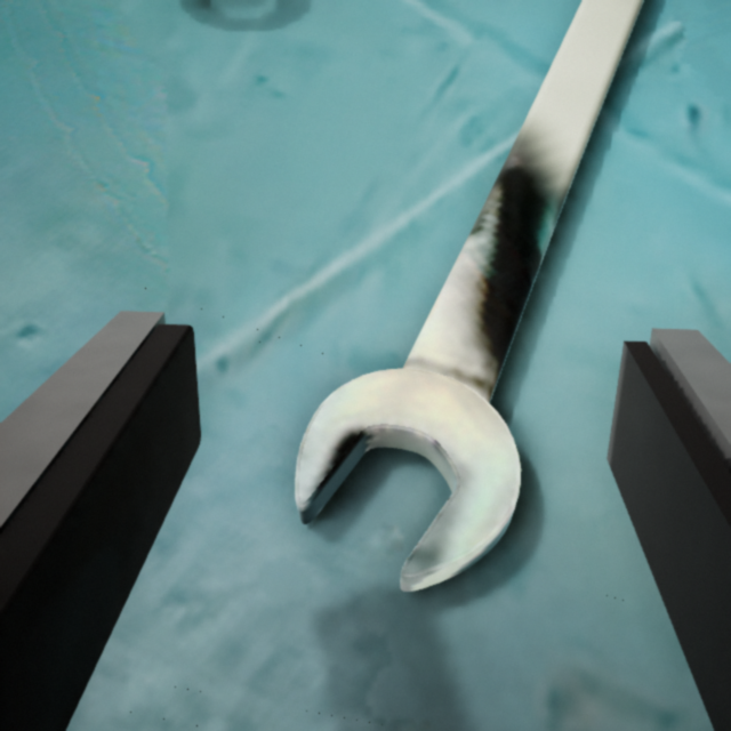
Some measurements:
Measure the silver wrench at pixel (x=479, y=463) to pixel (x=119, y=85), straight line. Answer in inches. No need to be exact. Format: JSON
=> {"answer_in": 4}
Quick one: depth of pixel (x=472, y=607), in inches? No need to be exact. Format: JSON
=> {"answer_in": 4}
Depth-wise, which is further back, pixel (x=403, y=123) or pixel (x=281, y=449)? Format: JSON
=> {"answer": "pixel (x=403, y=123)"}
